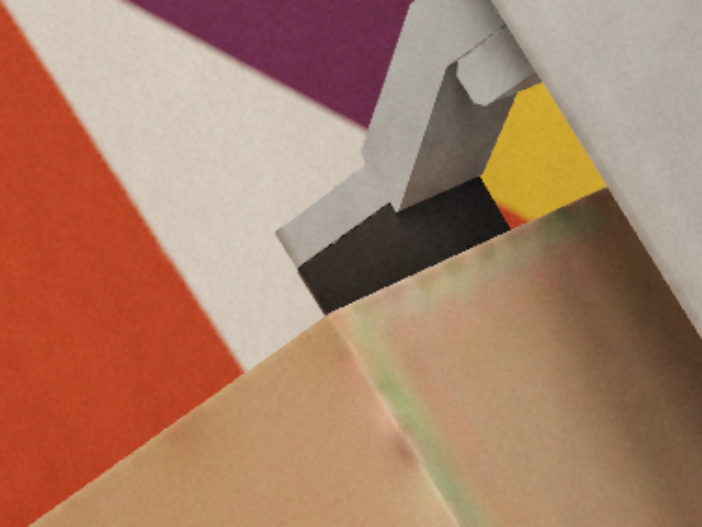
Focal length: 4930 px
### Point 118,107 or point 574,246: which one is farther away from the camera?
point 118,107

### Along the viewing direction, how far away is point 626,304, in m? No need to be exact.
0.54

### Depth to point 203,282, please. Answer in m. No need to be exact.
0.65

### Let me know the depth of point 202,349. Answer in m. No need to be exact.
0.64

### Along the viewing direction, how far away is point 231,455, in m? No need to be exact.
0.52

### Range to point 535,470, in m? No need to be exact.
0.52

